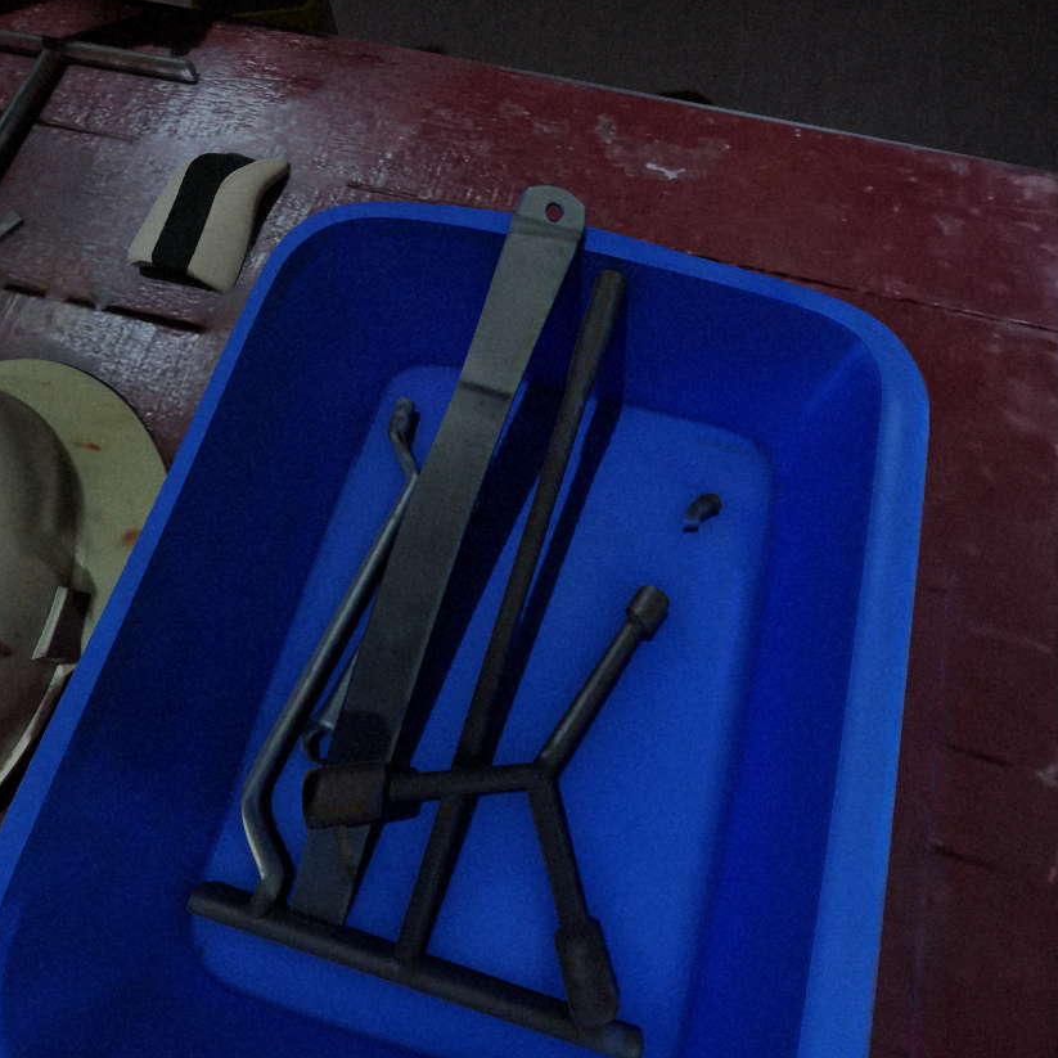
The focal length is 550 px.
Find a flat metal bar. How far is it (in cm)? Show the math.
Pixel: (414, 595)
Endpoints: (421, 468), (480, 489)
Span in the image = sqrt((480 - 421)^2 + (489 - 468)^2) = 63 px
Actual span: about 2.6 cm
Distance from the camera = focal length * actual span / span in the image = 550 * 2.6 / 63 = 22.7 cm
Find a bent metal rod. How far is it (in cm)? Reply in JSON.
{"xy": [265, 890], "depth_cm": 22.2}
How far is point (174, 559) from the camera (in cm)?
19.6
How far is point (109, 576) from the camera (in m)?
0.256
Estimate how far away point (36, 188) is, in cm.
33.5
